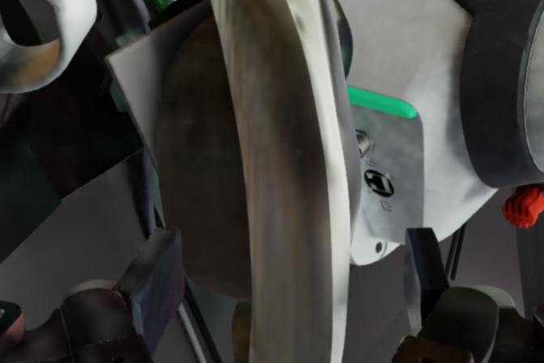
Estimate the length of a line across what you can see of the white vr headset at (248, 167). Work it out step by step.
Actual size: about 6.7 cm
Endpoints: (158, 173), (360, 160)
Size in the image = sqrt((360 - 158)^2 + (173 - 160)^2) = 202 px
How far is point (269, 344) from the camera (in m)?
0.186
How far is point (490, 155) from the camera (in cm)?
34.5
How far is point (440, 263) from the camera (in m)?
0.150
